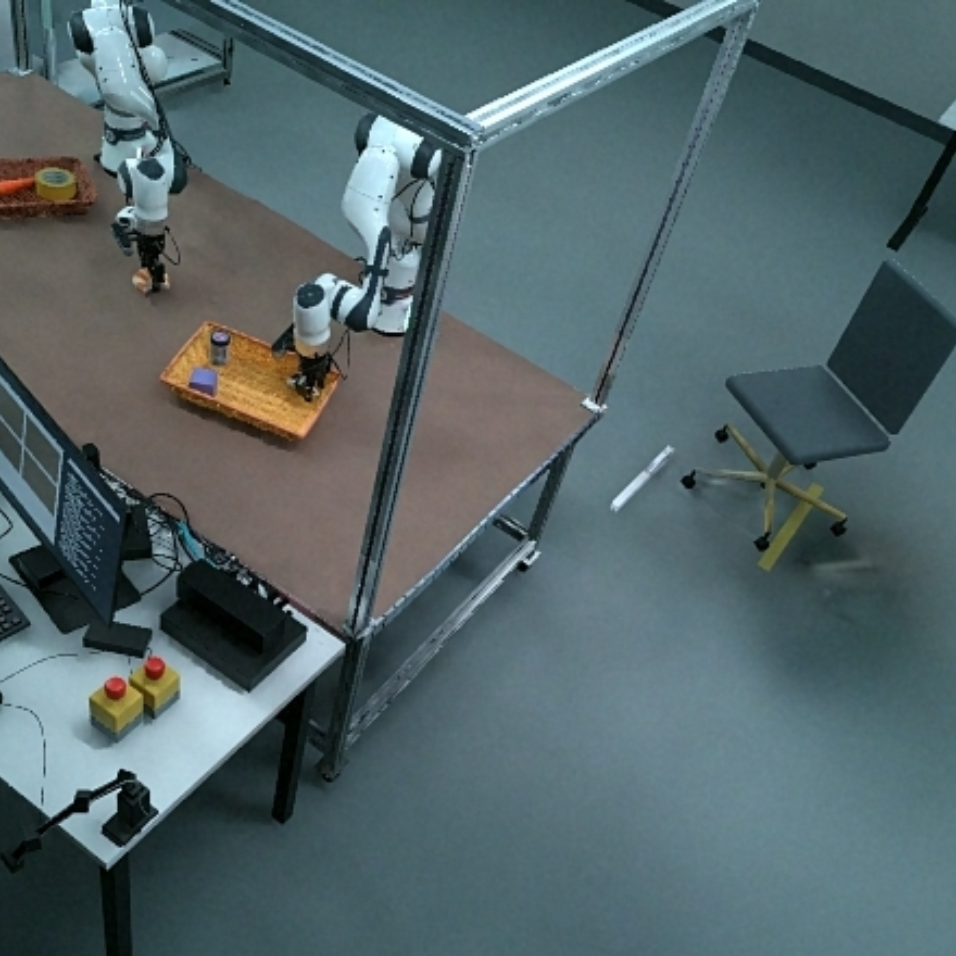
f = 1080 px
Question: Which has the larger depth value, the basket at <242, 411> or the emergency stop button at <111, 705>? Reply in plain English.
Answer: Probably the basket.

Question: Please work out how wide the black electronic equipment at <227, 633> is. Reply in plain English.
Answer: It measures about 0.18 m.

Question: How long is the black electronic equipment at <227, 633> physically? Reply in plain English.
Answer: Roughly 0.28 m at its longest.

